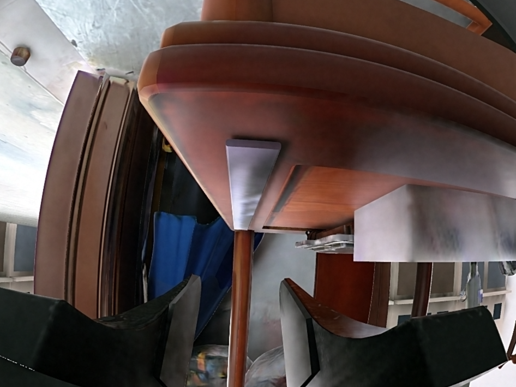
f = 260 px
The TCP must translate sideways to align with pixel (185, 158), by 2.6 centimeters left.
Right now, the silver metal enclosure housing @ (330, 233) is 20.0 centimeters from the gripper tips.
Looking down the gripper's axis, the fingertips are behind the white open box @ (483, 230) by 1.4 centimeters.
